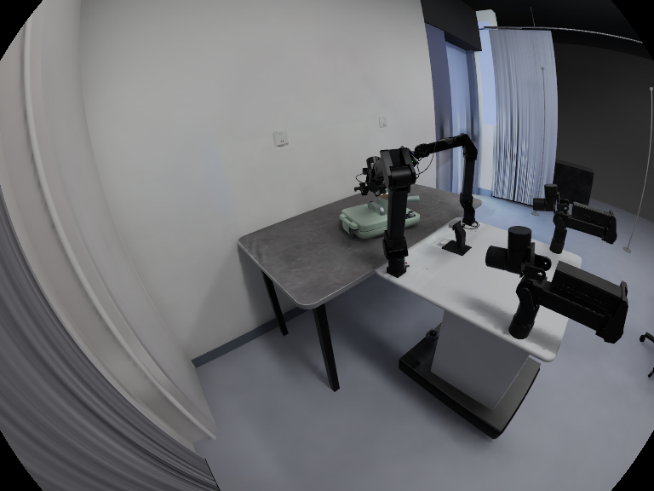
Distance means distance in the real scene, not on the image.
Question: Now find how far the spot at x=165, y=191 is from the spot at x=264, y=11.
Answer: 1.146m.

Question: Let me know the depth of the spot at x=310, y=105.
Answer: 1.407m.

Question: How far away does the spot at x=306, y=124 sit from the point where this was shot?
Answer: 1.441m.

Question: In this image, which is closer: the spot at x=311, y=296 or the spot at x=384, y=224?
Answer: The spot at x=311, y=296.

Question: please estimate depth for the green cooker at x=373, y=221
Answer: 1.170m.

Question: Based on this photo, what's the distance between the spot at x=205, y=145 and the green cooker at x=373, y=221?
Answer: 0.918m.

